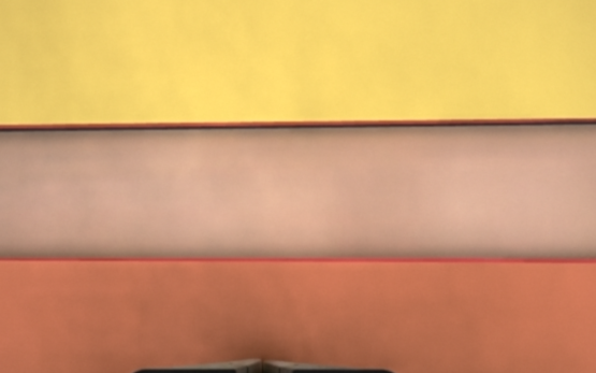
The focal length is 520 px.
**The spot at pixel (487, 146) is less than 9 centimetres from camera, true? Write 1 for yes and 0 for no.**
0

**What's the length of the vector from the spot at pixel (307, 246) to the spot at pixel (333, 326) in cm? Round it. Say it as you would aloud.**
three centimetres

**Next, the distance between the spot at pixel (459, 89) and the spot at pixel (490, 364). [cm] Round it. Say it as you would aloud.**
eleven centimetres

